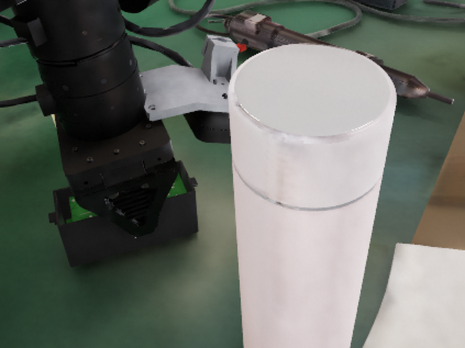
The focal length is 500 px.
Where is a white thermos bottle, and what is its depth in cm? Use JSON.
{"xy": [322, 251], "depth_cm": 19.6}
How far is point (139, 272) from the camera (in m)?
0.38
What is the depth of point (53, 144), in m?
0.51
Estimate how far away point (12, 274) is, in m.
0.39
